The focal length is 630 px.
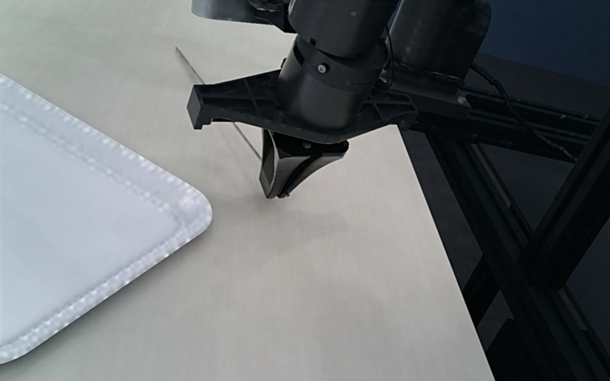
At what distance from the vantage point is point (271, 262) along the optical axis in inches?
16.67

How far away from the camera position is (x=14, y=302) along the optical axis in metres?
0.33

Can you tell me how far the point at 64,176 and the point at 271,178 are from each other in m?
0.14

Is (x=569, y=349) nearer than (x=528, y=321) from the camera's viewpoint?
Yes

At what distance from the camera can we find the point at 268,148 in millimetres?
456

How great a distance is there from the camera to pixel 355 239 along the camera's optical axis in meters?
0.47

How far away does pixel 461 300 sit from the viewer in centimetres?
44.7

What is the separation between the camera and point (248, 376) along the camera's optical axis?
0.34m

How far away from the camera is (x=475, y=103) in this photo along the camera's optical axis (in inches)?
30.50

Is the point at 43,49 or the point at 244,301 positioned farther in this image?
the point at 43,49

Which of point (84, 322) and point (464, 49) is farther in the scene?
point (464, 49)

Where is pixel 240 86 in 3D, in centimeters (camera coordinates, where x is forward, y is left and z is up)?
(40.1, 4.1, 6.6)

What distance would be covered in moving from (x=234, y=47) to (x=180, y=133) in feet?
0.73

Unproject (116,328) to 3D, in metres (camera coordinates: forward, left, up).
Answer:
(0.341, 0.103, -0.075)

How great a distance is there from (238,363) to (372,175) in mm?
262

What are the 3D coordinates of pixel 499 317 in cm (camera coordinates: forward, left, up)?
(166.6, -51.5, -33.8)

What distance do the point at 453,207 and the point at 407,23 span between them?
58.62 inches

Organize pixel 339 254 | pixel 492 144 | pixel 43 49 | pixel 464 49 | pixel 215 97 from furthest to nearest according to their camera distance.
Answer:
pixel 492 144 → pixel 464 49 → pixel 43 49 → pixel 339 254 → pixel 215 97

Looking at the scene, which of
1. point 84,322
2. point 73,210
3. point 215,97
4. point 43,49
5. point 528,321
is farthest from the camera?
point 43,49

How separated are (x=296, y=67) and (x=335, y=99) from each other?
0.098 feet

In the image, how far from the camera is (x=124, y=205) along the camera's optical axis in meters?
0.42

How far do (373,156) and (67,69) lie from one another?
0.29 meters

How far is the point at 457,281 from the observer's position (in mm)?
1748
